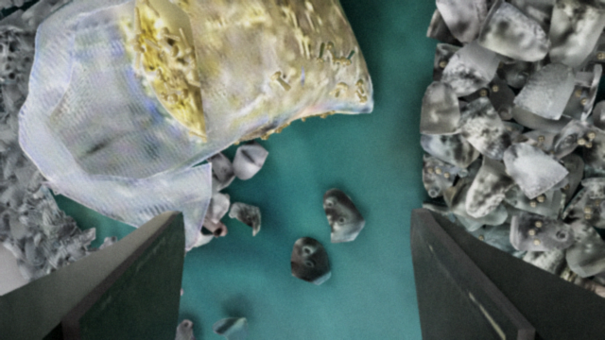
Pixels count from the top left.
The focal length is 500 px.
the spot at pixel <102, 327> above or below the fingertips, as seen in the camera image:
below
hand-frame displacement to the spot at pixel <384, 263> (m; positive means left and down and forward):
[-0.05, 0.07, 0.16]
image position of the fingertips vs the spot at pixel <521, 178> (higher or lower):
lower
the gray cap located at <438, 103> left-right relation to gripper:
right
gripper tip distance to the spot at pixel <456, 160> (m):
0.13
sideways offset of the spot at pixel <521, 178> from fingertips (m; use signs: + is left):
-0.09
